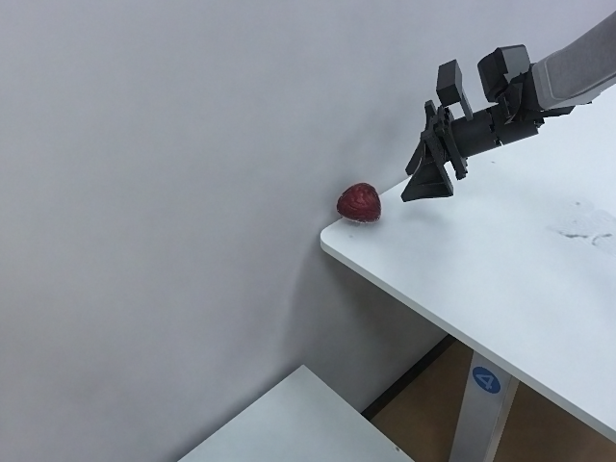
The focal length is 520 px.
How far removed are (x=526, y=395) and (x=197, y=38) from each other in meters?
1.30

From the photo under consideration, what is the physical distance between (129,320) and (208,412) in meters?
0.29

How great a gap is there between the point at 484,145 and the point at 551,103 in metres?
0.14

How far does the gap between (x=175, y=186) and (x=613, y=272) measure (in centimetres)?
61.7

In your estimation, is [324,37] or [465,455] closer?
[324,37]

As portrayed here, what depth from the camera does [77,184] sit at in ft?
1.80

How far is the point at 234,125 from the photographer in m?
0.66

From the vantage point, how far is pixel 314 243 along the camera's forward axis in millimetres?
880

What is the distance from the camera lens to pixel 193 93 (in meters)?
0.60

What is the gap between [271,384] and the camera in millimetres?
984

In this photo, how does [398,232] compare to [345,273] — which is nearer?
[398,232]

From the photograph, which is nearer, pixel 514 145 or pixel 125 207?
pixel 125 207

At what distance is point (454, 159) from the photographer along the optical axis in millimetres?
727

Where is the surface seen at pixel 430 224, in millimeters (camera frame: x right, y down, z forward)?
(201, -10, 847)

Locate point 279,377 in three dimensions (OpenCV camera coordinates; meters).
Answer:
(-0.054, 0.281, 0.992)

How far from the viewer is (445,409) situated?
4.588 ft

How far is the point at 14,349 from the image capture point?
0.58 metres
